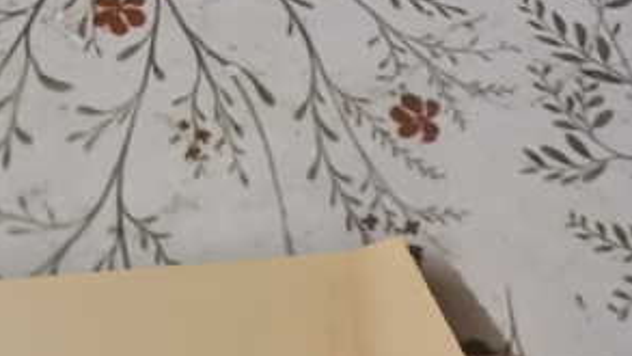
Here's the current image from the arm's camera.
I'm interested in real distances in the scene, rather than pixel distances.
Q: Judging from the image, how far is the point at (130, 236) from the point at (67, 52)?
A: 60 mm.
Q: Can you estimate how far the point at (37, 329) is from the point at (272, 339)?
A: 54 mm.
Q: From where this photo was taken, how far away is the point at (326, 39)?
A: 245 mm.
Q: Hey, which is nearer the camera, the point at (67, 52) or the point at (272, 339)?
A: The point at (272, 339).
Q: What distance separates the point at (417, 171) from the camera?
A: 226 mm.
Q: Give me the range from the camera to the point at (37, 329).
A: 204 mm.
Q: what's the real distance the point at (417, 171) to the point at (326, 39)
A: 48 mm.
Q: How far into the scene is the point at (246, 268), counting from the camera?
A: 211 mm.
